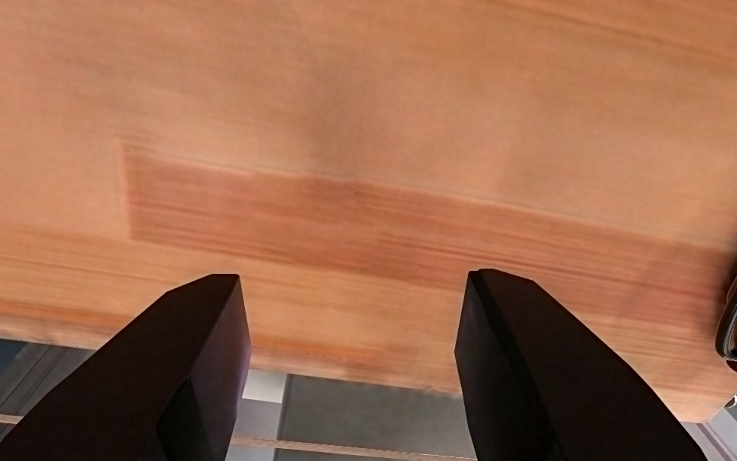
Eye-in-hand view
camera-to-point column 279, row 456 distance - 0.427 meters
farther from camera (point column 237, row 337 vs point column 634, row 429) - point column 237, row 337
camera range to point column 493, row 297 - 0.069 meters
point column 310, row 455 camera depth - 0.428 meters
point column 188, row 401 depth value - 0.053 meters
point column 192, row 311 observed depth - 0.065 meters
